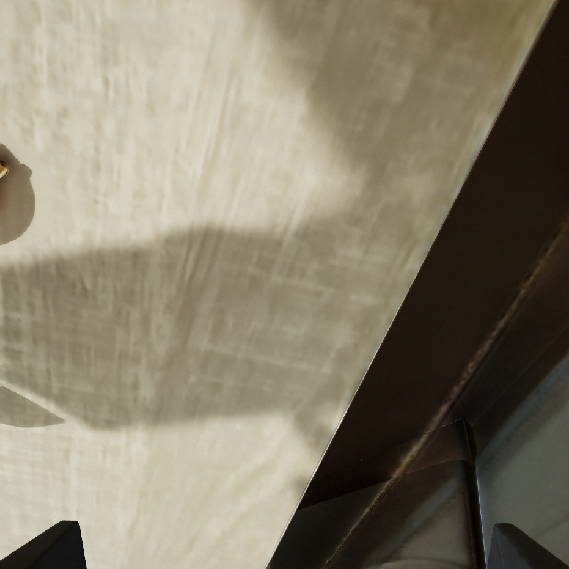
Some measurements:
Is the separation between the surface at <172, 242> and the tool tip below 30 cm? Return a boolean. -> true
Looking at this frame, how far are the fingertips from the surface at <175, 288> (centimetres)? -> ~14.0 cm
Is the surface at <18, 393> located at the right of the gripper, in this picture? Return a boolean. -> false
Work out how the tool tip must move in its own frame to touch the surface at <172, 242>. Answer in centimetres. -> left by 4.2 cm, up by 1.5 cm and forward by 12.6 cm
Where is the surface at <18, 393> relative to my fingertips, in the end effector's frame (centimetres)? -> left by 11.7 cm, down by 5.8 cm and forward by 15.2 cm
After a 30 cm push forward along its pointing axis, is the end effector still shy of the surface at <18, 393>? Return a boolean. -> false
